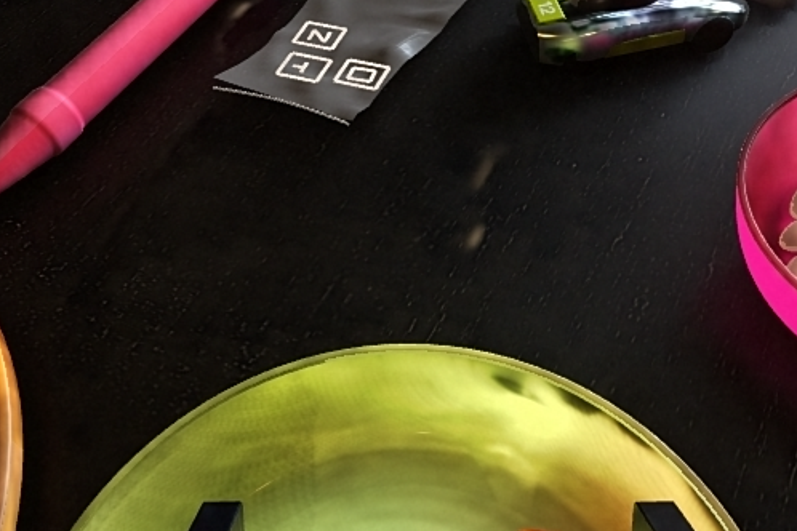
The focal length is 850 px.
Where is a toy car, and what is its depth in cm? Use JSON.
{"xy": [578, 29], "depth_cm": 34.8}
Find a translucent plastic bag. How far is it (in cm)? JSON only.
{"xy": [399, 2], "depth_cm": 41.1}
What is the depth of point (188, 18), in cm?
40.4
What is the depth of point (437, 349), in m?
0.24
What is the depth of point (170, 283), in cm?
32.0
